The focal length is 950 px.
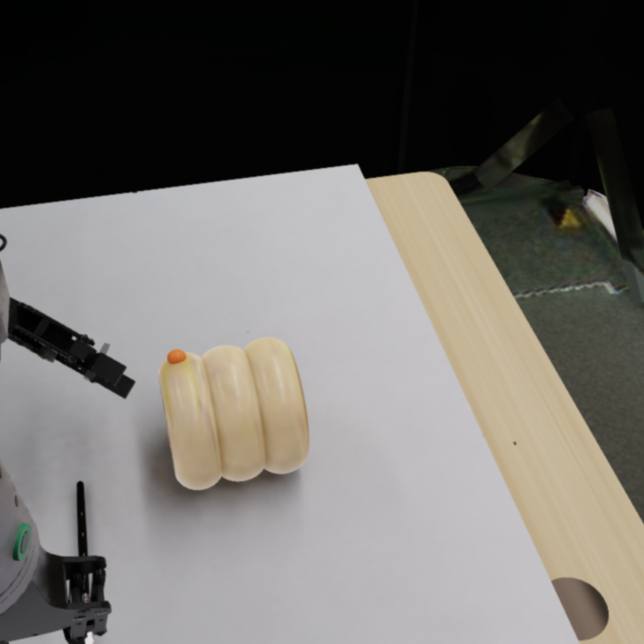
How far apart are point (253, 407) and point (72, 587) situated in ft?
0.793

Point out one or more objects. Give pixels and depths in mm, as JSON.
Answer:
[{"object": "black makeup brush", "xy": [81, 532], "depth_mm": 691}, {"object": "cream ribbed cup", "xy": [204, 410], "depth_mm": 666}]

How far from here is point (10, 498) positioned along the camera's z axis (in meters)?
0.324

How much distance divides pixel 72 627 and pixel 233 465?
0.236m

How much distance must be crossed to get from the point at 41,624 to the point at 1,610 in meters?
0.089

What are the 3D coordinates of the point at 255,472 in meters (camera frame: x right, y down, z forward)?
(-0.049, 0.111, 0.697)

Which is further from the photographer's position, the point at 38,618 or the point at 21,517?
the point at 38,618

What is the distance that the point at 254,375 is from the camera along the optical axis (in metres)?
0.685

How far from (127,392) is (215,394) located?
2.74 inches

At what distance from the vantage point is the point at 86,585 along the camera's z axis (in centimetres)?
66.0

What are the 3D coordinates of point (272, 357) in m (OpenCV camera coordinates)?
(-0.036, 0.026, 0.689)

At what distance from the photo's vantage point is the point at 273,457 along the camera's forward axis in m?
0.688

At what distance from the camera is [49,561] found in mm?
428

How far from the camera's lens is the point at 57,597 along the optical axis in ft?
1.385

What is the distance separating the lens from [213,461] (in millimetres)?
674

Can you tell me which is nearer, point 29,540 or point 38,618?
point 29,540

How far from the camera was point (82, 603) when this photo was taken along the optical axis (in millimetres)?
430

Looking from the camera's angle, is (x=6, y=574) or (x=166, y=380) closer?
(x=6, y=574)
